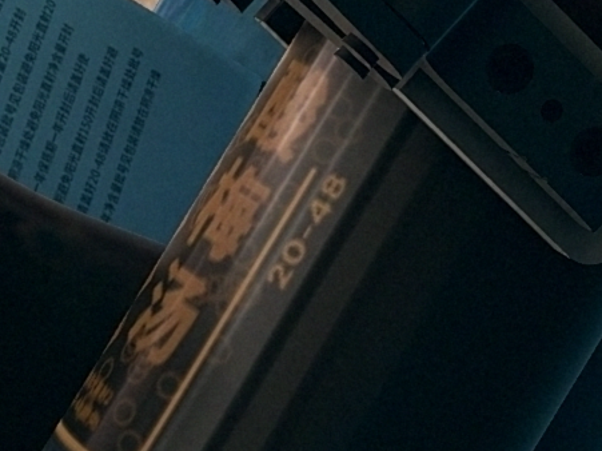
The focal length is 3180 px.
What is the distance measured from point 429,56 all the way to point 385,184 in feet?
0.099

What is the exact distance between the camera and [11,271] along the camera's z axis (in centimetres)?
48.7

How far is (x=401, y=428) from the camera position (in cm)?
41.9

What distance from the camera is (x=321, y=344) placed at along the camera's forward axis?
41.8 centimetres

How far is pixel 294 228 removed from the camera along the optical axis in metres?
0.421

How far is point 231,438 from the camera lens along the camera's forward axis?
0.419 meters

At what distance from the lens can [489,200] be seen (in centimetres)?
41.7

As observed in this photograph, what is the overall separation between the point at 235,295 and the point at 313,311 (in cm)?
1.2

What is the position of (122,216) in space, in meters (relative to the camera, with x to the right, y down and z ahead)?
(-0.034, -0.002, 0.605)

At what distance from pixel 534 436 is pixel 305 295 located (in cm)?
4.1

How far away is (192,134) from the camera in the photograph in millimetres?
622

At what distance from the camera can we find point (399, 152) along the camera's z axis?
1.372 ft

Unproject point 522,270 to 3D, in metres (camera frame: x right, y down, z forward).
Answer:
(0.029, 0.006, 0.420)

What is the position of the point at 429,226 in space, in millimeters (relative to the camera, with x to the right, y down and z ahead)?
(17, 0, 417)

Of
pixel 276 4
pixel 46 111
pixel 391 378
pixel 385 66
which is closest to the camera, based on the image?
pixel 385 66

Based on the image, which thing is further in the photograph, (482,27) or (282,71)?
(282,71)

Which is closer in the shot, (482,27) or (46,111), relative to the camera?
(482,27)

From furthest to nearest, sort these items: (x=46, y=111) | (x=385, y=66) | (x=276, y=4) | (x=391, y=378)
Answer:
(x=46, y=111) > (x=276, y=4) > (x=391, y=378) > (x=385, y=66)

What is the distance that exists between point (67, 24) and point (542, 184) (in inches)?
8.78

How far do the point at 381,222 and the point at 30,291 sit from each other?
8.8 cm

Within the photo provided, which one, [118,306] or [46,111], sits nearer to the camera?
[118,306]

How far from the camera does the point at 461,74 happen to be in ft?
1.305

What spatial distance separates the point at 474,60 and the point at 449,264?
0.032 m
